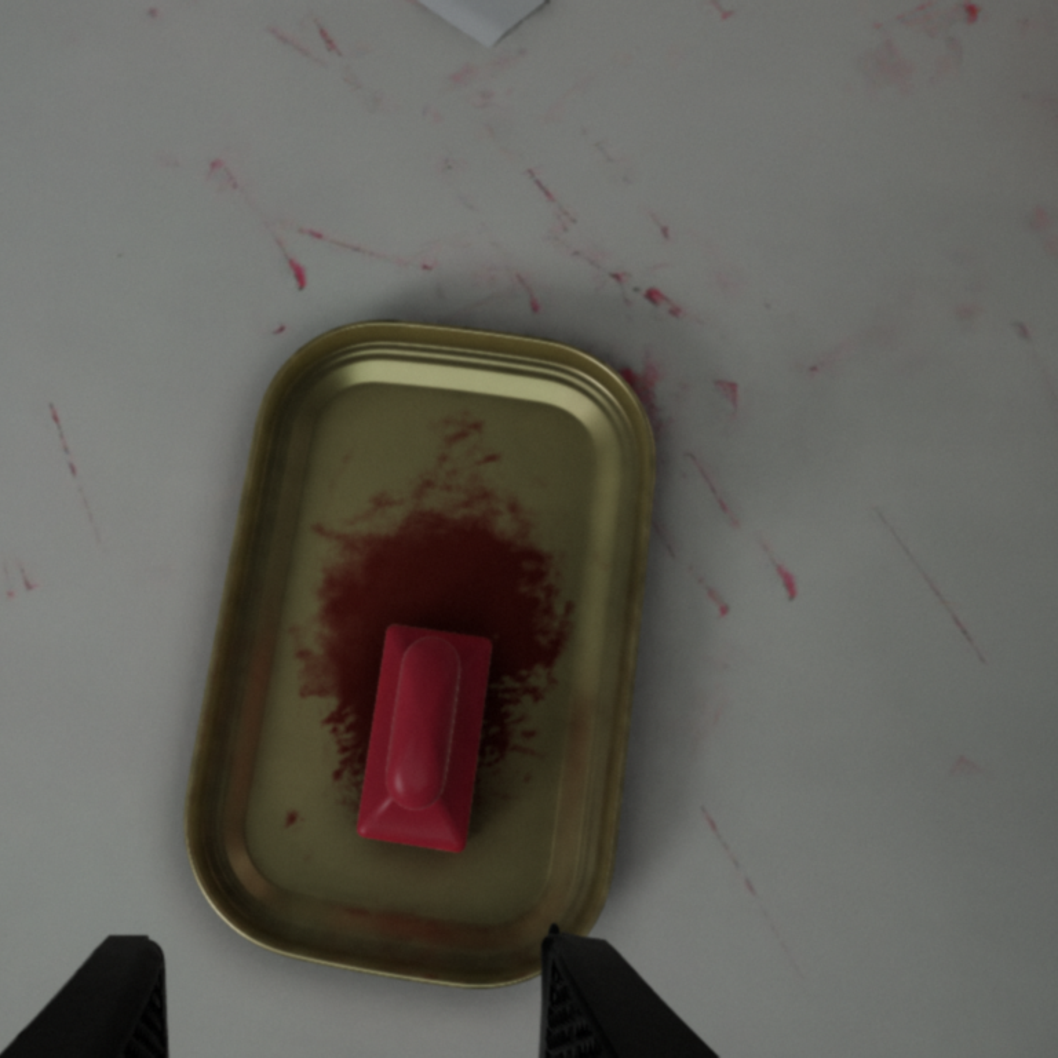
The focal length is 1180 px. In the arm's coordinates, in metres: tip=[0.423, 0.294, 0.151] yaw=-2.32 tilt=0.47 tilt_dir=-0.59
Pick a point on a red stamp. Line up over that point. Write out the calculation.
Red stamp: at (402, 795)
Where the gripper would land: (399, 921)
Offset right in the picture ≈ 0.002 m
Offset up in the picture ≈ 0.024 m
Picture right, in the arm's axes = (cos(yaw), sin(yaw)) = (cos(-2.32), sin(-2.32)) = (-0.681, -0.732)
Picture up, in the arm's axes = (-sin(yaw), cos(yaw)) = (0.732, -0.681)
Move = offset right × picture right + offset up × picture up = 0.002 × (-0.681, -0.732) + 0.024 × (0.732, -0.681) = (0.016, -0.018) m
Target = tip + move = (0.423, 0.294) + (0.016, -0.018) = (0.439, 0.276) m
Length of the move = √(0.016² + (-0.018)²) = 0.024 m
Lined up before the move (within 0.02 m)? 0.024 ≥ 0.02, so no
